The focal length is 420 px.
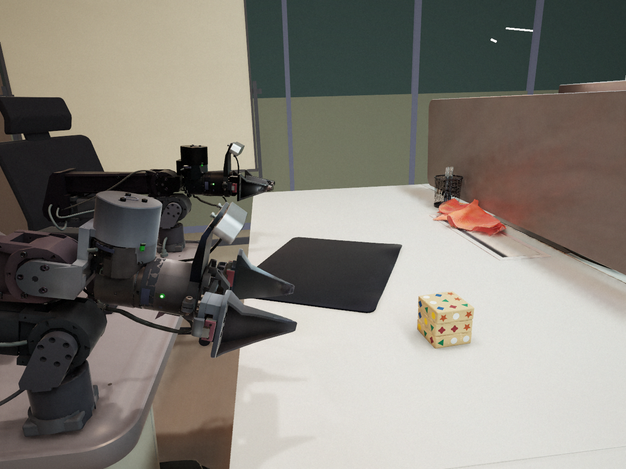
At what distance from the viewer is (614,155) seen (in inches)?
30.07

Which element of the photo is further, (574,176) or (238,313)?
(574,176)

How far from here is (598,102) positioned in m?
0.788

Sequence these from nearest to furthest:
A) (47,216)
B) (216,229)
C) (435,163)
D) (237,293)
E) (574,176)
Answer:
(216,229)
(237,293)
(574,176)
(47,216)
(435,163)

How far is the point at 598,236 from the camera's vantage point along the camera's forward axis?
81.8 centimetres

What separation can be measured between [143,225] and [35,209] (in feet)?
4.990

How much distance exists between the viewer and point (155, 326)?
46.0cm

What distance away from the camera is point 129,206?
0.397 metres

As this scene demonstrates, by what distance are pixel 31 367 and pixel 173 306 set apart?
5.91 inches

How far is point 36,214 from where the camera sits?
1.625 metres

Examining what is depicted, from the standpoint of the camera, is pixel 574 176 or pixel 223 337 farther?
pixel 574 176

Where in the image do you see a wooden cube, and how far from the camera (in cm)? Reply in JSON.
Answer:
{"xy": [438, 314], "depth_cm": 57.3}

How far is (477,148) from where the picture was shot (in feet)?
4.104

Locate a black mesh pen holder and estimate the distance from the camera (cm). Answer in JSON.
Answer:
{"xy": [435, 204], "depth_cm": 141.2}

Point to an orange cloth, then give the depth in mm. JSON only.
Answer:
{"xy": [465, 215], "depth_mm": 1159}

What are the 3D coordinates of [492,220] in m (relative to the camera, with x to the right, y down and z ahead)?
(0.487, -0.039, 1.140)

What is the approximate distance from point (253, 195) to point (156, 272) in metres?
0.550

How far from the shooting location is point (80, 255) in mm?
414

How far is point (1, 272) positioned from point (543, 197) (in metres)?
1.016

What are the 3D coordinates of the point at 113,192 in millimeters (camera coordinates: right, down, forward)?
(-205, -43, 431)
